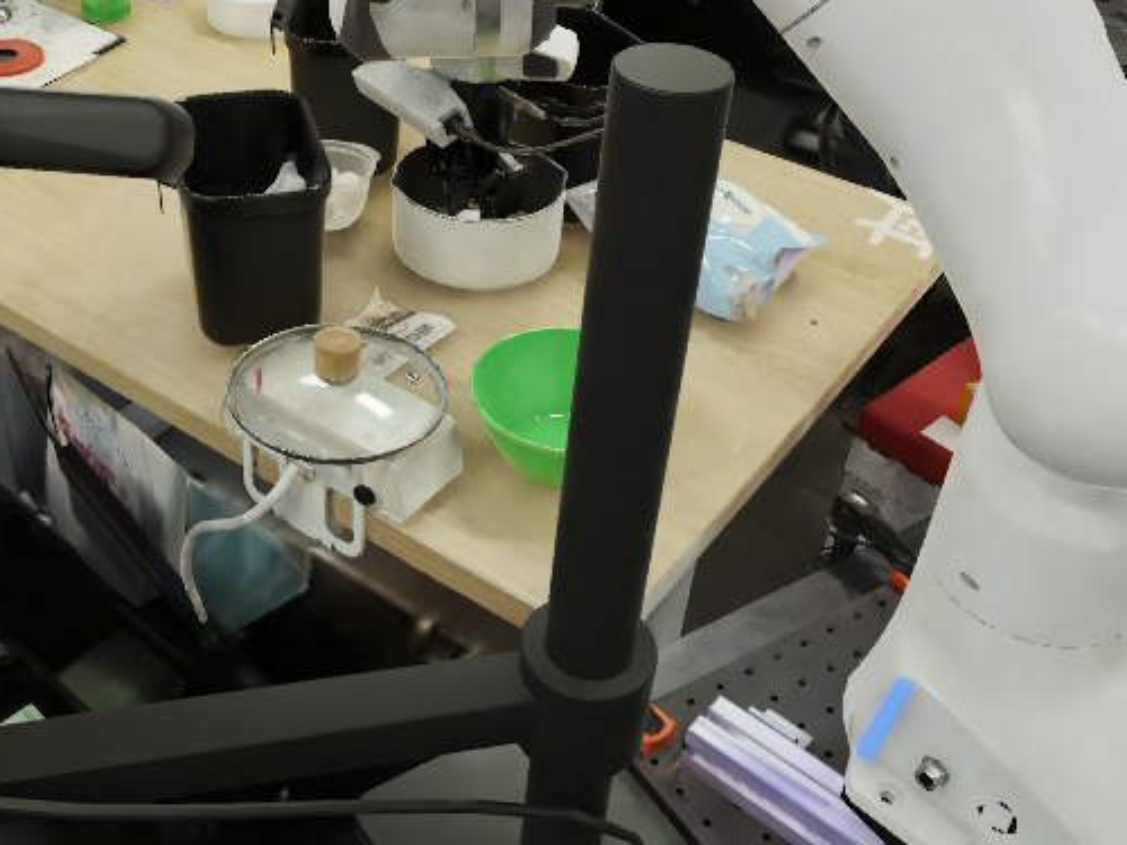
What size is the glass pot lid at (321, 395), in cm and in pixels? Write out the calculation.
Real size ≈ 16.8 cm
Edge pixels: (225, 395), (448, 395)
Apparent size = 448 − 225 = 223 px
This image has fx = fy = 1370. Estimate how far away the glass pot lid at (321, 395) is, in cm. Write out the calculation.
Distance = focal length × real size ÷ apparent size = 1370 × 16.8 ÷ 223 = 103.2 cm
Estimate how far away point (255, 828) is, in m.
1.639
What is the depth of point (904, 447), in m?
1.428
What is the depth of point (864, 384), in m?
2.270
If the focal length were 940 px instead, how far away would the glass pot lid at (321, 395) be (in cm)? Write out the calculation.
Distance = focal length × real size ÷ apparent size = 940 × 16.8 ÷ 223 = 70.8 cm
